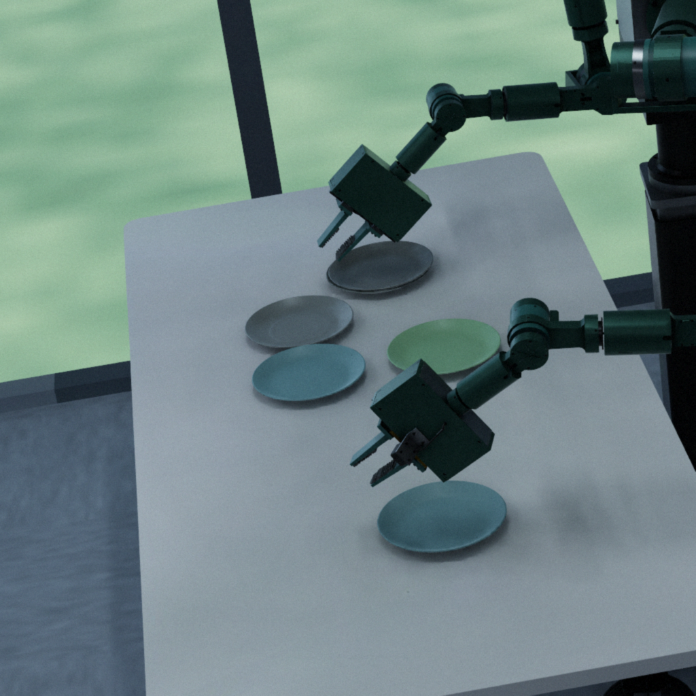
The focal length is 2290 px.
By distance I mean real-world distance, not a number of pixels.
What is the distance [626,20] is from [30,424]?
230.4cm

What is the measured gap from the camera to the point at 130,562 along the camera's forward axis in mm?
4686

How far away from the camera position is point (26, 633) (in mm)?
4510

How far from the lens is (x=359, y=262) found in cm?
399.1

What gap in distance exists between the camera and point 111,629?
447.9 centimetres

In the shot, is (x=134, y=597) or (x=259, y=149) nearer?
(x=134, y=597)

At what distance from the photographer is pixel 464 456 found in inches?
122.03

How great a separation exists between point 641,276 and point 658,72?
249.1 centimetres

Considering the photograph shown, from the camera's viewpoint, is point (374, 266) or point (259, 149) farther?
point (259, 149)

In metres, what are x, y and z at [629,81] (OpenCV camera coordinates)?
(0.365, -0.345, 2.969)

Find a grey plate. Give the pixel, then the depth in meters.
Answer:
(288,326), 3.825 meters

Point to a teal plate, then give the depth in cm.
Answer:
(289,369), 368.9 cm

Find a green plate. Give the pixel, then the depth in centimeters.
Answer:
(451, 342), 369.4 centimeters

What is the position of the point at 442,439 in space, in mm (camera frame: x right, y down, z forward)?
(128, 123, 3093)

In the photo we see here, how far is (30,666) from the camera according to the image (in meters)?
4.406

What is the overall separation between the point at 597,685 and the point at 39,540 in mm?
1319

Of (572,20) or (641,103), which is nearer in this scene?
(641,103)

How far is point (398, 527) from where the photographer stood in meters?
3.226

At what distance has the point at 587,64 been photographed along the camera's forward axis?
3.839 m

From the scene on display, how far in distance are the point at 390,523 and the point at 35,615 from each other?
1.523 m
